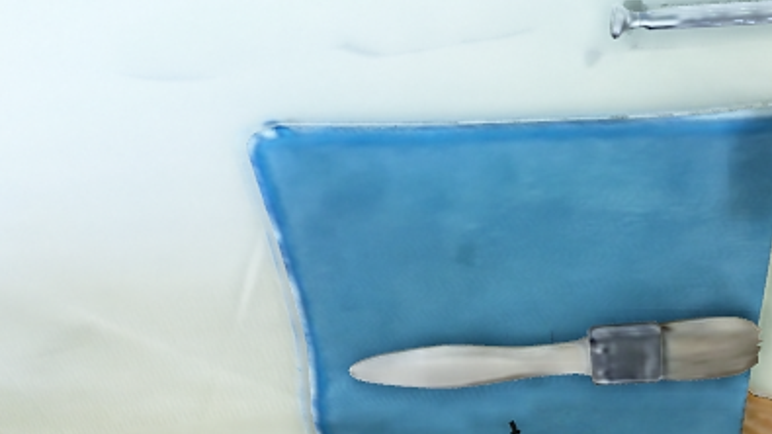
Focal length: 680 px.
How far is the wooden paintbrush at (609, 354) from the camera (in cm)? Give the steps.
True size ≈ 16.1 cm
Edges: (350, 372), (758, 344)
Apparent size = sqrt((758 - 350)^2 + (372 - 344)^2) = 409 px
Distance = focal length * true size / apparent size = 680 * 16.1 / 409 = 26.8 cm
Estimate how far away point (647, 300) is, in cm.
26.3
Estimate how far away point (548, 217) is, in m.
0.253
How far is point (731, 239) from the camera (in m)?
0.249
